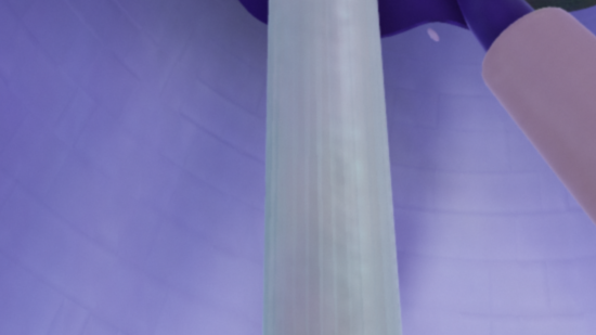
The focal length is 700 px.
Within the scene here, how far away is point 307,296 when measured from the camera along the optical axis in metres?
0.10

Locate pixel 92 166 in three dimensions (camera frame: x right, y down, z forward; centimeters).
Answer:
(-3.9, 0.0, 13.1)

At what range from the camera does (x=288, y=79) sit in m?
0.11

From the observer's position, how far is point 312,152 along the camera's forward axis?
10.3 centimetres

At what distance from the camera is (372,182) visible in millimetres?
105

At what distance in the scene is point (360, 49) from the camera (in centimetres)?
10.6

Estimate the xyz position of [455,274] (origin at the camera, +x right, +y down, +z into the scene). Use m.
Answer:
(0.034, 0.023, 0.153)

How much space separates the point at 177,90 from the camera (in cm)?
15.4

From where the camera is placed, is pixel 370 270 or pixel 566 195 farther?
pixel 566 195

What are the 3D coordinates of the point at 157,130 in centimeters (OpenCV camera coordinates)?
(-2.9, -0.8, 14.6)

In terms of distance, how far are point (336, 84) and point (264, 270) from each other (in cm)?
3.1

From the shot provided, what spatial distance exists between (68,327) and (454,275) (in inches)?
3.18

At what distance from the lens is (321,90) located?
0.340 ft

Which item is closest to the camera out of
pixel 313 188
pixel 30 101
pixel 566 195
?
pixel 313 188

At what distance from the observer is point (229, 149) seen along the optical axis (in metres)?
0.16

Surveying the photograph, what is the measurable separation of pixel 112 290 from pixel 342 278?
0.05 meters

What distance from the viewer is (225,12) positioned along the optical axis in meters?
0.18

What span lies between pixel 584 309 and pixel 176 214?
0.08 m

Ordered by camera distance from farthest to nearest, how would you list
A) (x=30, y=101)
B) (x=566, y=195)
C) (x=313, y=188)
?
(x=566, y=195) → (x=30, y=101) → (x=313, y=188)

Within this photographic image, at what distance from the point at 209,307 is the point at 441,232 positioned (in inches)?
2.22

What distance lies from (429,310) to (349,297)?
51 millimetres
